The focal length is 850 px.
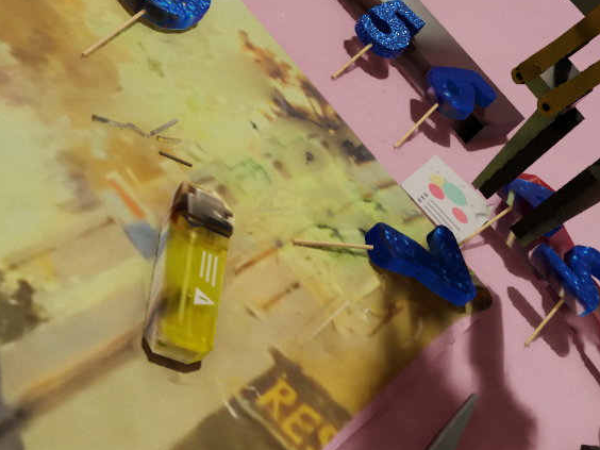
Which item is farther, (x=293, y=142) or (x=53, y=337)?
(x=293, y=142)

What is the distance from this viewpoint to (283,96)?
0.459 m

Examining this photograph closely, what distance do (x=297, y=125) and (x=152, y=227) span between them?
5.14 inches

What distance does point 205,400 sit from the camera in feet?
1.022

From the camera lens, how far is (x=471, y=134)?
0.549m

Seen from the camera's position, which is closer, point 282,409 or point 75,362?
point 75,362

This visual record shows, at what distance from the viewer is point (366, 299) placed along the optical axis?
40.0 cm

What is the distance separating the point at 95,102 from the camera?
37.0 cm

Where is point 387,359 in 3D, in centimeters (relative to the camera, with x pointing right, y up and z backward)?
(4.0, -6.0, -38.4)

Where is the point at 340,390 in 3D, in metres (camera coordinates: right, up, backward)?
(0.017, -0.069, -0.355)

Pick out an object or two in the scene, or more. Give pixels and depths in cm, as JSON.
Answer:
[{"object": "blue glitter number seven", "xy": [447, 257], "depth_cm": 44.3}, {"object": "yellow lighter", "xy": [201, 246], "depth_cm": 34.5}, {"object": "blue glitter topper number", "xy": [581, 282], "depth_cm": 47.2}]

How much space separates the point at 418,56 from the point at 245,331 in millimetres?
277

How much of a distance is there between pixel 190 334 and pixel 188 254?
0.122 ft

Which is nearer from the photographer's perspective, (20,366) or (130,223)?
(20,366)

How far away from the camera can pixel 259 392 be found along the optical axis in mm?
329

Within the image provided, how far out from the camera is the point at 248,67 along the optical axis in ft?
1.492

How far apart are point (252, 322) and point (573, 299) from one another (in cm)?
20.5

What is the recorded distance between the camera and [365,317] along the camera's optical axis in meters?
0.391
